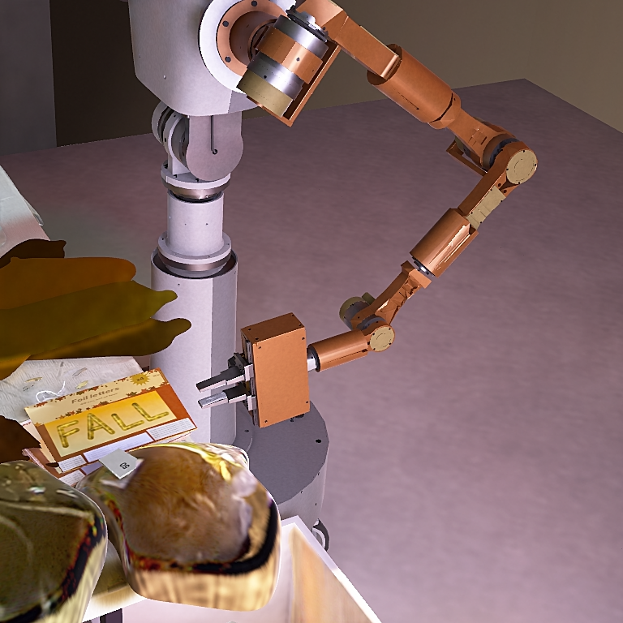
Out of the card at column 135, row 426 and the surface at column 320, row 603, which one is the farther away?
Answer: The surface at column 320, row 603
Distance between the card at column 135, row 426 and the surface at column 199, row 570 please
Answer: Approximately 0.33 meters
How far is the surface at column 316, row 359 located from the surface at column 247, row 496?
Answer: Approximately 0.33 meters
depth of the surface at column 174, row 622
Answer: Approximately 2.20 meters
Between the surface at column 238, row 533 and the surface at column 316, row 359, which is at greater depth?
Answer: The surface at column 316, row 359
